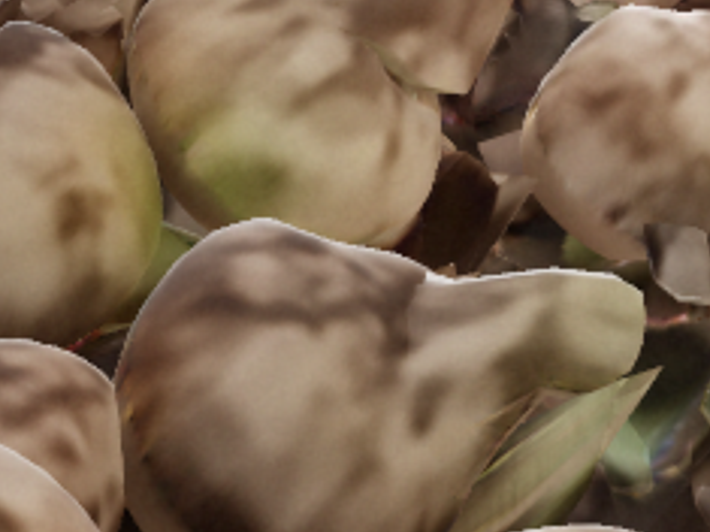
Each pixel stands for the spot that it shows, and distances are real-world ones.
* **est. distance the point at (460, 207) to the point at (49, 234):** 7.0 cm.
* **the garlic bulb at (300, 367) observed depth:** 16.4 cm.
* **lens-to-point at (49, 234) distance:** 19.5 cm.
* **camera depth of the point at (460, 207):** 23.5 cm.
